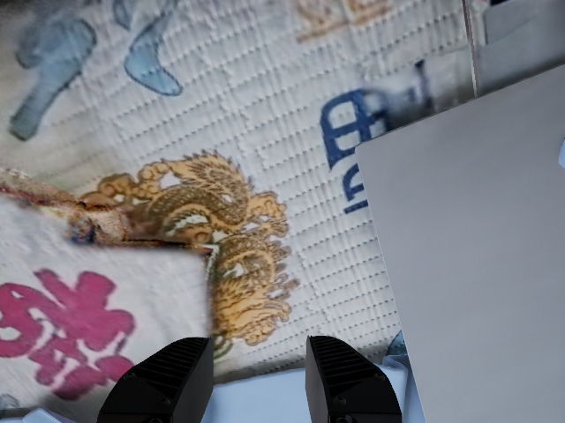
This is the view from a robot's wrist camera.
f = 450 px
**what's the real distance the surface at x=549, y=127 to the surface at x=282, y=374
In mm, please. Reply in plain English.**
Between the surface at x=549, y=127 and the surface at x=282, y=374, the distance is 230 mm.

**From the camera's point of view, is the surface at x=436, y=398 or the surface at x=370, y=378 farther away? Reply in plain English.**
Of the surface at x=370, y=378 and the surface at x=436, y=398, the more distant from the viewpoint is the surface at x=436, y=398.

**What is the Euclidean distance between the surface at x=516, y=82 and the surface at x=132, y=380, in mm? Reply in plain English.**
Measured in 3D, the distance from the surface at x=516, y=82 to the surface at x=132, y=380 is 220 mm.

**Can you tell how far the surface at x=132, y=380 is from the camera, in mm? Reply in plain English.**
In camera coordinates, the surface at x=132, y=380 has a depth of 153 mm.

**Compare the surface at x=458, y=342 with the surface at x=516, y=82: which one is closer to the camera? Reply in plain English.**
Between the surface at x=458, y=342 and the surface at x=516, y=82, the lens is nearest to the surface at x=516, y=82.

**Where along the depth axis is the surface at x=549, y=127, counting from the camera, in mm? Reply in plain English.**
The range from the camera to the surface at x=549, y=127 is 237 mm.

**What distance separates the surface at x=282, y=374 from the camera, in mm? Reply in plain English.**
The estimated depth of the surface at x=282, y=374 from the camera is 323 mm.

